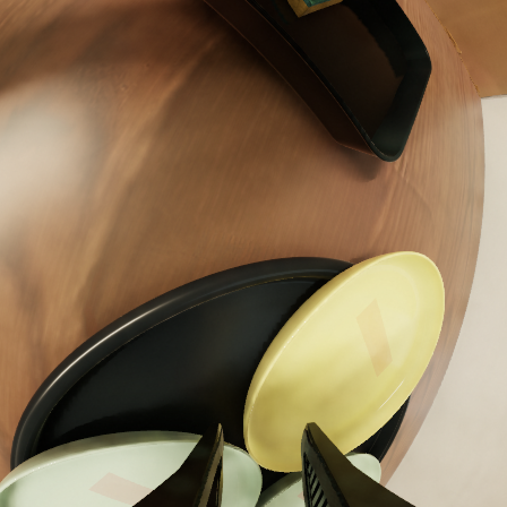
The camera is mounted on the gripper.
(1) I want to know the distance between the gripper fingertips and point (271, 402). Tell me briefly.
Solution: About 6.2 centimetres.
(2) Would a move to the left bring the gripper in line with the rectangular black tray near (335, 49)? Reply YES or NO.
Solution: NO
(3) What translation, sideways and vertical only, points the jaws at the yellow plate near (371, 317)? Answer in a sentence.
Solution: Go 7.7 centimetres to the right and 0.9 centimetres up.
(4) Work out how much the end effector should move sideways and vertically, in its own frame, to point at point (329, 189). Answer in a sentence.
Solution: The alignment correction needed for point (329, 189) in gripper coordinates is 4.9 centimetres to the right and 9.1 centimetres up.
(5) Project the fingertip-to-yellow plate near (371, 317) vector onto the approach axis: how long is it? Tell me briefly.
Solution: 8.0 centimetres more.
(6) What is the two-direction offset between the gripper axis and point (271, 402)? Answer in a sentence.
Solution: Aligning the claw with point (271, 402) in the gripper's frame takes 0.8 centimetres to the right and 3.4 centimetres down.
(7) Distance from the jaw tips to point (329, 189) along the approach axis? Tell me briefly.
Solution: 10.7 centimetres in the pointing direction.
